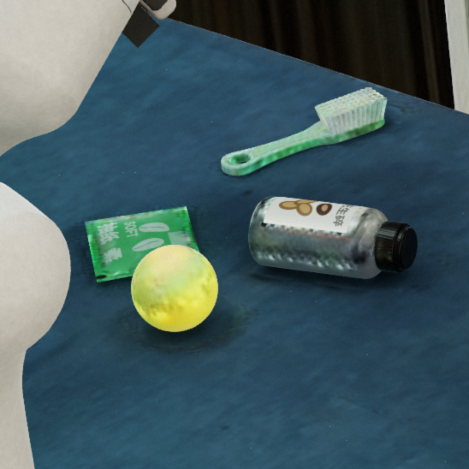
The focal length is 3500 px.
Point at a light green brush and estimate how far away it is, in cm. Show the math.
Position in the image: (350, 107)
Opposite edges: (220, 162), (386, 103)
Span in pixels = sqrt((386 - 220)^2 + (162 - 103)^2) = 176 px
Physical span: about 15.1 cm
Depth = focal length * physical span / span in pixels = 3500 * 15.1 / 176 = 300.3 cm
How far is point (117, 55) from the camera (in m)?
3.187
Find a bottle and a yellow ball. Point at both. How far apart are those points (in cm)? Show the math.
Bottle: at (300, 243), depth: about 276.3 cm
Yellow ball: at (191, 295), depth: about 270.6 cm
Difference in the image plane: about 9.8 cm
Depth difference = 276.3 - 270.6 = 5.7 cm
Total distance = sqrt(difference in the image plane^2 + depth difference^2) = sqrt(9.8^2 + 5.7^2) = 11.3 cm
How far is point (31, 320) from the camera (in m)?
2.119
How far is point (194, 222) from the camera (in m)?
2.894
